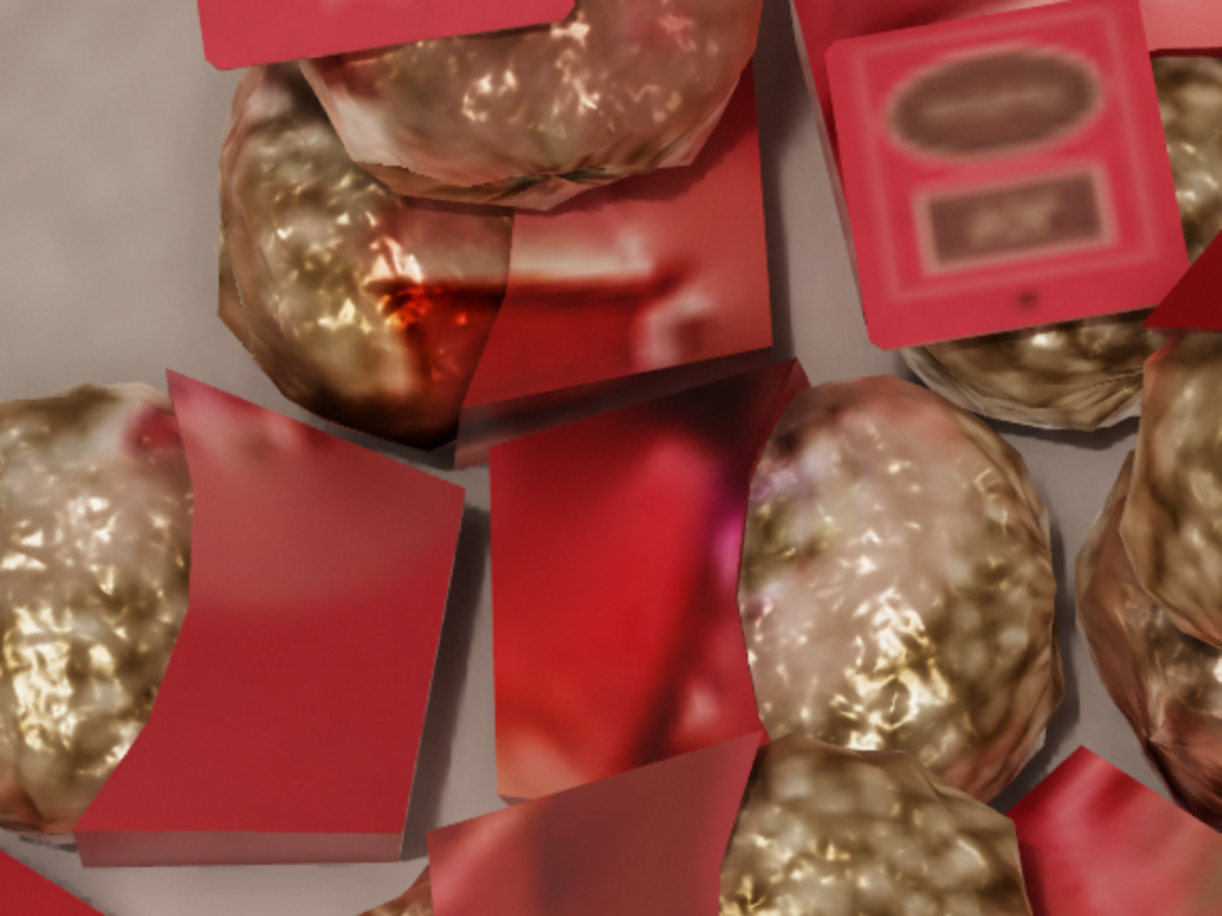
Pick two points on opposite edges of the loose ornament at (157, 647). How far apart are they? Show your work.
Physical size: about 7.8 cm
Edge pixels: (117, 866), (206, 385)
Apparent size = sqrt((206 - 117)^2 + (866 - 385)^2) = 489 px
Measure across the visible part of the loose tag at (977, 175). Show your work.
Physical size: about 5.0 cm
Edge pixels: (848, 197), (1166, 144)
Apparent size = sqrt((1166 - 848)^2 + (197 - 144)^2) = 322 px
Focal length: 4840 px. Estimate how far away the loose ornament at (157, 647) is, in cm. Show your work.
Distance from the camera = focal length * physical size / apparent size = 4840 * 7.8 / 489 = 77.2 cm
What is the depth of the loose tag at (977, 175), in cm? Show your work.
Distance from the camera = focal length * physical size / apparent size = 4840 * 5.0 / 322 = 75.2 cm
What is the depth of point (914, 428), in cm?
74.8
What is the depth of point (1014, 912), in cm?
69.9
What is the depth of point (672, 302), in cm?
76.4
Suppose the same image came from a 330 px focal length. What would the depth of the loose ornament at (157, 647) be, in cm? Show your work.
Distance from the camera = focal length * physical size / apparent size = 330 * 7.8 / 489 = 5.3 cm
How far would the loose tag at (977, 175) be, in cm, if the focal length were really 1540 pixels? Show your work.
Distance from the camera = focal length * physical size / apparent size = 1540 * 5.0 / 322 = 23.9 cm
